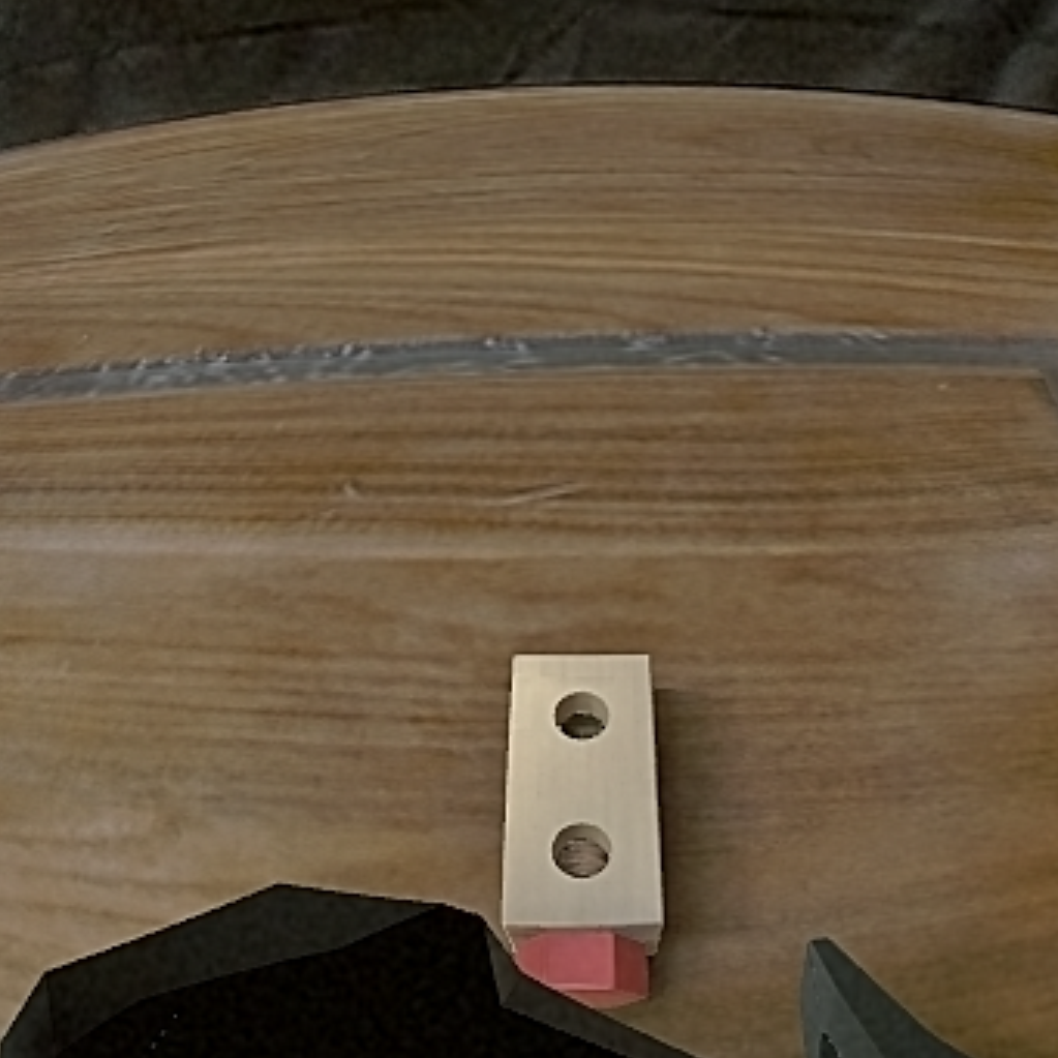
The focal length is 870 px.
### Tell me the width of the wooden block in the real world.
3.0 cm

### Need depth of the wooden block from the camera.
16.8 cm

